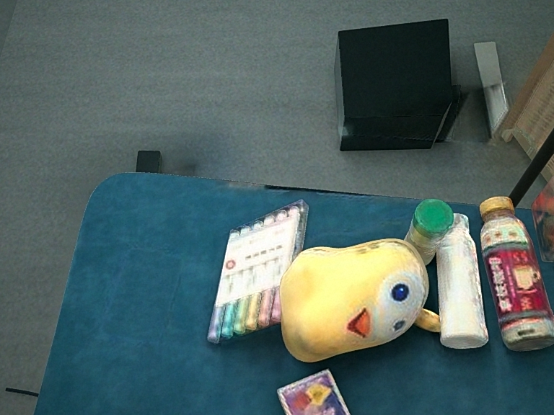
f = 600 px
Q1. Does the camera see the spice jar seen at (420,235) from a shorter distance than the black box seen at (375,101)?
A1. Yep.

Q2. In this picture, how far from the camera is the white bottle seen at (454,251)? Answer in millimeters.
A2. Looks like 693 mm.

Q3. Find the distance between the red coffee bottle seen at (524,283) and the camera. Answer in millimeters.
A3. The camera is 661 mm from the red coffee bottle seen at (524,283).

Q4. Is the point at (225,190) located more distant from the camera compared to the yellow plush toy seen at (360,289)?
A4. Yep.

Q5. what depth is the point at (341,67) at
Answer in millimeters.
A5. The depth is 1655 mm.

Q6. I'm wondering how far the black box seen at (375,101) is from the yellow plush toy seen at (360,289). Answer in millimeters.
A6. Around 1057 mm.

